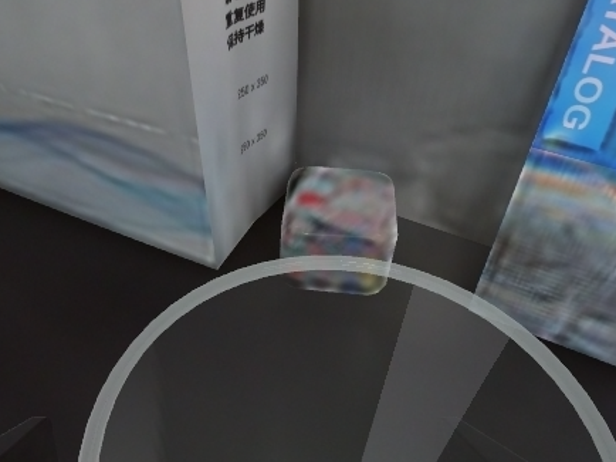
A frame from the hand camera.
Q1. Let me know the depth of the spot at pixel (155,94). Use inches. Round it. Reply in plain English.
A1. From the viewpoint of this photo, the spot at pixel (155,94) is 8 inches away.

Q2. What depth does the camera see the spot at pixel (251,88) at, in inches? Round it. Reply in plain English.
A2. Looking through the camera, the spot at pixel (251,88) is about 9 inches away.

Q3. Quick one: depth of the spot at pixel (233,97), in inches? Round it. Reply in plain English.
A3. Looking through the camera, the spot at pixel (233,97) is about 9 inches away.

